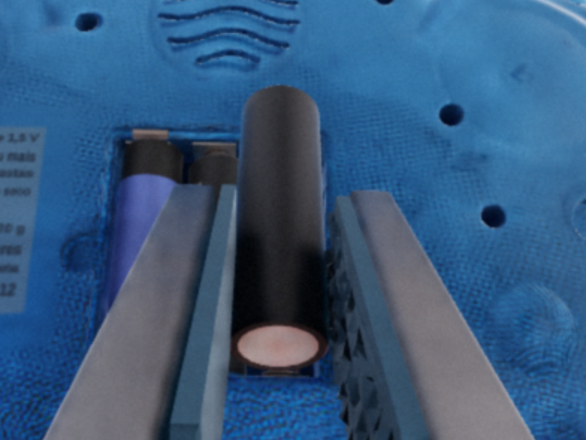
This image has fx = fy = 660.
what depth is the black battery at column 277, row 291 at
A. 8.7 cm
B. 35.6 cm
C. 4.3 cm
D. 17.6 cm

A

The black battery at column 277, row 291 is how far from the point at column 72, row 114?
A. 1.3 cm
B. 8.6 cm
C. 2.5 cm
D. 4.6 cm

B

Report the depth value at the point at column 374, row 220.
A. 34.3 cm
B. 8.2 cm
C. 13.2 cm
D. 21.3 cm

B

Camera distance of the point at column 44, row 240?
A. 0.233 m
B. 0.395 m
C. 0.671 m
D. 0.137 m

D

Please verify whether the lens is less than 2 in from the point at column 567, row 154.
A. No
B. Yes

A

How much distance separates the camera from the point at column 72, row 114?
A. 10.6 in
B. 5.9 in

B

